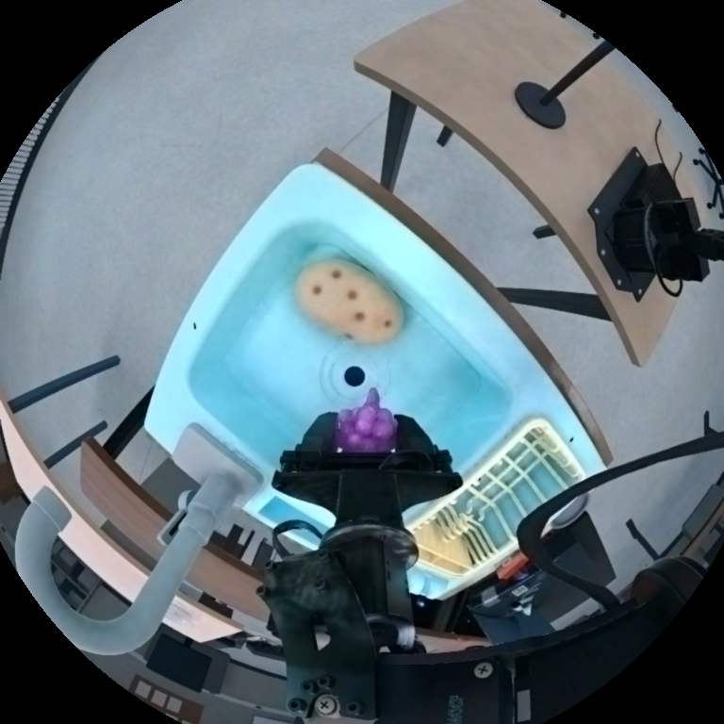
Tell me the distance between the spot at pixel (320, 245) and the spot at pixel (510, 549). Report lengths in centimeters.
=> The distance is about 35.7 centimeters.
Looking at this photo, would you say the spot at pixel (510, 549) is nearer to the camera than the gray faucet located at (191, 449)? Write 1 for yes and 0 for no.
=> 0
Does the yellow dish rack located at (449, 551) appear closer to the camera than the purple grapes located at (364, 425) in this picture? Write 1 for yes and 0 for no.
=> 0
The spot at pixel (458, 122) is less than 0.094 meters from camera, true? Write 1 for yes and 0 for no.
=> 0
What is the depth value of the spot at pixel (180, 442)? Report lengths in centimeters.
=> I'd say 18.6 centimeters.
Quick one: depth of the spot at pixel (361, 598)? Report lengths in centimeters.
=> The camera is 6.1 centimeters from the spot at pixel (361, 598).
